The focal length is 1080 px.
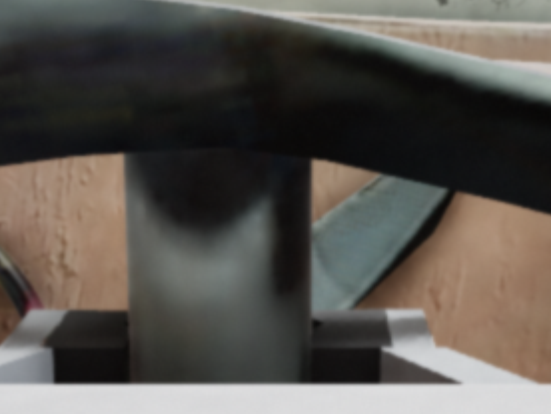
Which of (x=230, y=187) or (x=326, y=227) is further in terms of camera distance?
(x=326, y=227)

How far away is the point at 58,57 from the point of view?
4.44 inches

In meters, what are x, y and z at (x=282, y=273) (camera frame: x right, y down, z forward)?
(0.001, 0.007, 0.121)

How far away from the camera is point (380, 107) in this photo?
0.11m

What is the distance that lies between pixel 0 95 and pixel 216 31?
0.02 metres

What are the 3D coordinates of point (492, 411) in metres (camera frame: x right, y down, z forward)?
(0.017, 0.016, 0.083)

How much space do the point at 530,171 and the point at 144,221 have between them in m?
0.04

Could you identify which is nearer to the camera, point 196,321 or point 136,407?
point 136,407

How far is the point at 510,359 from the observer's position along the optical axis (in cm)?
41.6

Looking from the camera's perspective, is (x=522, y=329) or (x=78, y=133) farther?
(x=522, y=329)

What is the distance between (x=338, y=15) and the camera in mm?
403

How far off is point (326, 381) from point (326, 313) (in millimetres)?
13

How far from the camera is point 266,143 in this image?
4.52 inches

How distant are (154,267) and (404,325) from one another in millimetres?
32

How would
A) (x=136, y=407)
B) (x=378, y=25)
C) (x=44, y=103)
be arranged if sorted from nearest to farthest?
(x=136, y=407) → (x=44, y=103) → (x=378, y=25)

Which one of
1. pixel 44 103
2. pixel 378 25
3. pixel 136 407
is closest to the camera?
pixel 136 407

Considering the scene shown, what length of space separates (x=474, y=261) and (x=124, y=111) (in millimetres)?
309

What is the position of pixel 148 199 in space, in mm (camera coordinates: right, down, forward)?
(-14, -1, 119)

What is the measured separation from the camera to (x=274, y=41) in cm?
11.2

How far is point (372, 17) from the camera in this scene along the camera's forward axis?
1.318ft

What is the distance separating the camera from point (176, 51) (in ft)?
0.37

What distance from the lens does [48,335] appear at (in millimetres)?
130

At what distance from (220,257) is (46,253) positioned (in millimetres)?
310
